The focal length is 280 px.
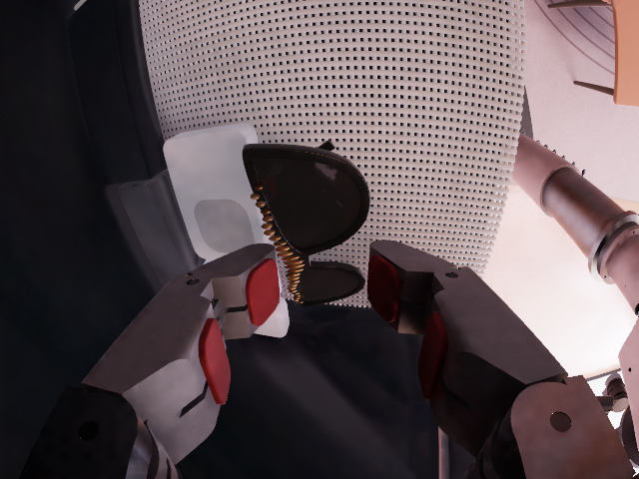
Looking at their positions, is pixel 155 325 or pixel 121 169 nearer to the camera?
pixel 155 325

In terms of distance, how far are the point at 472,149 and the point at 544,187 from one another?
616 millimetres

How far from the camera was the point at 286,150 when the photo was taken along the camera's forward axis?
100 mm

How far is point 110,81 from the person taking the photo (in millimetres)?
118

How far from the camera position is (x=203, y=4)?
11.1 cm

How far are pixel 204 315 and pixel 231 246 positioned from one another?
11.0 cm

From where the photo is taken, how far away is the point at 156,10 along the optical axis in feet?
0.373

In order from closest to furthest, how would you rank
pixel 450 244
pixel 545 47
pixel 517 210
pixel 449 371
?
pixel 449 371
pixel 450 244
pixel 545 47
pixel 517 210

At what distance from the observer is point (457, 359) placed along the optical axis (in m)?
0.066

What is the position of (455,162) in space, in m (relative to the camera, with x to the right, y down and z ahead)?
(0.078, -0.044, 0.141)

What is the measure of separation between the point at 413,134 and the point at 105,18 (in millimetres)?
204

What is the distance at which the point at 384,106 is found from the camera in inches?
5.25

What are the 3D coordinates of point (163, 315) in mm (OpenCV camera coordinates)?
(-53, 26, 82)

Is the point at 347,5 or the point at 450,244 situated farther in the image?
the point at 450,244

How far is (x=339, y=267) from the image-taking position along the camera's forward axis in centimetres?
16.0

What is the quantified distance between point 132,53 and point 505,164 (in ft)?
0.786

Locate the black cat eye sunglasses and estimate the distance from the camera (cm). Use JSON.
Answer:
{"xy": [333, 196], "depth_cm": 11.8}

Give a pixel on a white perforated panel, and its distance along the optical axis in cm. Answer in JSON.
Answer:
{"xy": [203, 41], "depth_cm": 12.5}

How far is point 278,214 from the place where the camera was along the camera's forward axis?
123 millimetres
